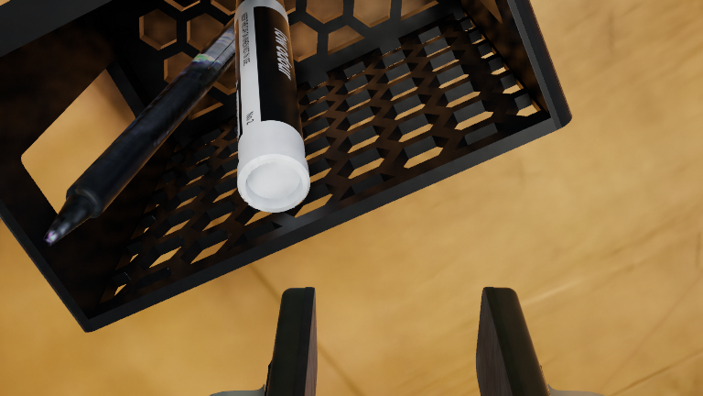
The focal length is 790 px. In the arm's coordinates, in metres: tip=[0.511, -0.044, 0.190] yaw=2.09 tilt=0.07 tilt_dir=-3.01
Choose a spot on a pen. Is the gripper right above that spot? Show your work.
Pen: pixel (176, 105)
Where the gripper would land: (364, 84)
Error right in the image ≈ -0.061 m
Error up in the image ≈ 0.015 m, after correcting for the viewing angle (in raw pixels, the point is below the landing spot)
Image right, in the arm's axes = (cos(yaw), sin(yaw)) = (cos(2.09), sin(2.09)) = (-0.496, 0.868)
Image up, in the arm's axes = (-sin(yaw), cos(yaw)) = (-0.868, -0.496)
Move = error right × image right + error up × image up = -0.061 × (-0.496, 0.868) + 0.015 × (-0.868, -0.496) = (0.017, -0.060) m
Goal = tip + move = (0.511, -0.044) + (0.017, -0.060) = (0.528, -0.104) m
Length of the move = √(0.017² + (-0.060)²) = 0.062 m
Lined up (within 0.02 m)? 0.062 ≥ 0.02, so no
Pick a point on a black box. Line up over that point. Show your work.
Black box: pixel (40, 42)
Where the gripper would land: (364, 84)
Error right in the image ≈ -0.101 m
Error up in the image ≈ 0.033 m
Image right, in the arm's axes = (cos(yaw), sin(yaw)) = (cos(2.09), sin(2.09)) = (-0.496, 0.868)
Image up, in the arm's axes = (-sin(yaw), cos(yaw)) = (-0.868, -0.496)
Move = error right × image right + error up × image up = -0.101 × (-0.496, 0.868) + 0.033 × (-0.868, -0.496) = (0.021, -0.104) m
Goal = tip + move = (0.511, -0.044) + (0.021, -0.104) = (0.532, -0.148) m
Length of the move = √(0.021² + (-0.104)²) = 0.106 m
Lined up before the move (within 0.02 m)? 0.106 ≥ 0.02, so no
